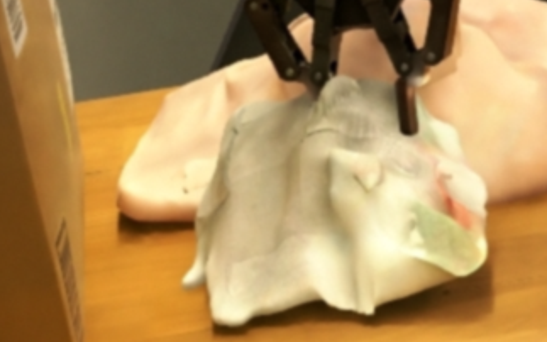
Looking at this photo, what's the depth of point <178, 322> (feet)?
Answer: About 10.6 ft.
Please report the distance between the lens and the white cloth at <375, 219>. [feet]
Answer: It's roughly 10.4 ft from the lens.
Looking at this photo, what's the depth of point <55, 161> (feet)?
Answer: Its depth is about 10.4 ft.
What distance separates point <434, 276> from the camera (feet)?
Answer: Close to 10.3 ft.
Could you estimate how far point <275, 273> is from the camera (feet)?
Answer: Depth: 10.5 ft.
